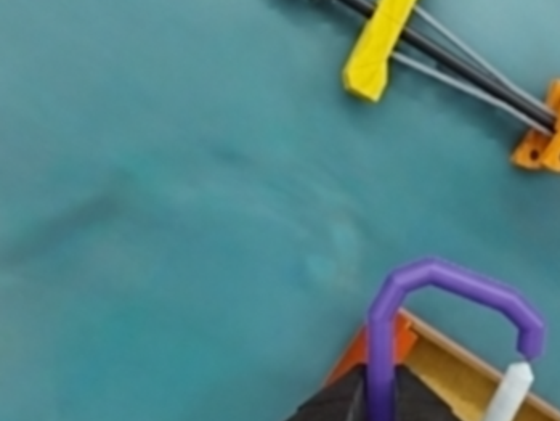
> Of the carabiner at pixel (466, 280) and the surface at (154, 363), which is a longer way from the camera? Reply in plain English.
The surface at (154, 363), by depth.
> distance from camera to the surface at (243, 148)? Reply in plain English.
About 21.4 cm.
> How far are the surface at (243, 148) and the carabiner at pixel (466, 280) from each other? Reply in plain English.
I get 12.1 cm.
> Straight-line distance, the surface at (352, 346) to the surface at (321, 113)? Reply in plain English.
10.6 cm
